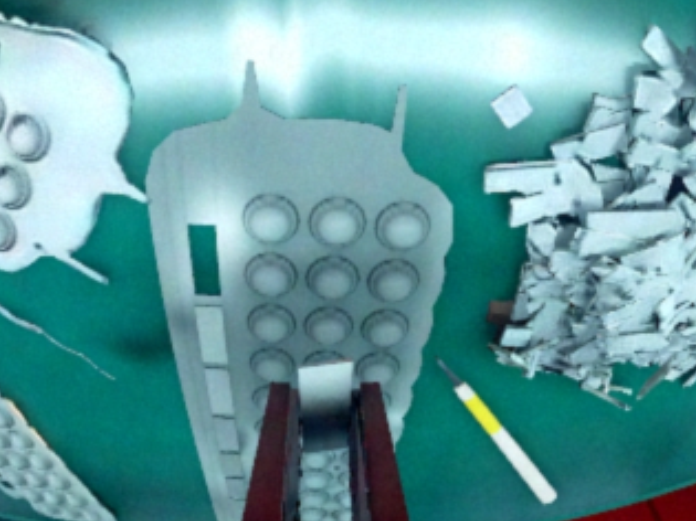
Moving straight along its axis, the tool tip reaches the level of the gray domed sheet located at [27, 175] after 70 millimeters.
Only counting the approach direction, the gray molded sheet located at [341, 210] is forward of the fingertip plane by 68 millimeters.
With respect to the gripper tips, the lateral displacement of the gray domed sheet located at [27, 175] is 112 millimeters left.
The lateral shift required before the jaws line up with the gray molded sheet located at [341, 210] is 5 millimeters right.
